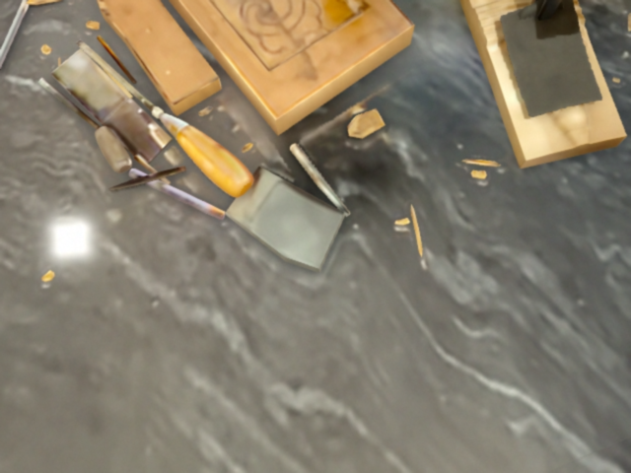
How far is the grey whetstone at 296,222 from me, looking through this camera (inches)?

26.0

Estimate the true distance between the wooden block at 179,68 and the grey whetstone at 296,222. (Unit: inches)

7.7

Work out how far the spot at pixel 553,78 is from the small gouge at 107,142. (Unit: inches)

16.9

Distance from camera to the wooden block at 179,68: does it exceed 60 inches?

No.

